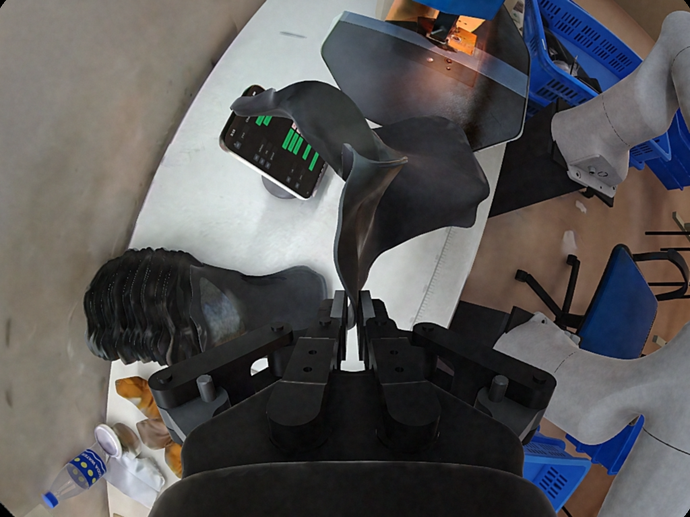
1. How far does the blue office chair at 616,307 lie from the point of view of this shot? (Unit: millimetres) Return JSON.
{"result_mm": 651}
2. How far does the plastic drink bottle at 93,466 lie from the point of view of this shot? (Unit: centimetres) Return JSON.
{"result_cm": 31.4}
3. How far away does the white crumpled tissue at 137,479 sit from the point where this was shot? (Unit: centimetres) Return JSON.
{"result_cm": 38.1}
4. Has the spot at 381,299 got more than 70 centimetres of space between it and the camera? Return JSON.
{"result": false}
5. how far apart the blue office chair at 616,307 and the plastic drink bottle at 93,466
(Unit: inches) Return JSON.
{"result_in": 55.9}
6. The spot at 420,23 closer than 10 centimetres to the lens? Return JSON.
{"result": false}
